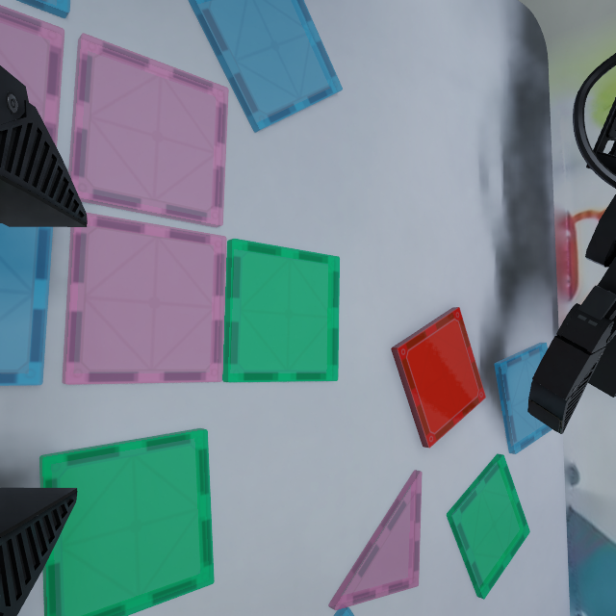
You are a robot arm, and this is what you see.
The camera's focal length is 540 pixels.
- the pink square tile @ [139, 123] depth from viewpoint: 25cm
- finger-to-blue square tile @ [283, 37] gap: 22cm
- the red square tile @ [444, 402] left/right of gripper: right
- the pink square tile @ [139, 123] left-right relation to gripper: right
- gripper aim correction toward the pink triangle tile @ [396, 536]: right 15cm; down 12cm
- tip-to-green square tile @ [302, 293] offset: right 9cm; up 3cm; forward 11cm
- lateral gap from the gripper to the point at [490, 185]: right 24cm
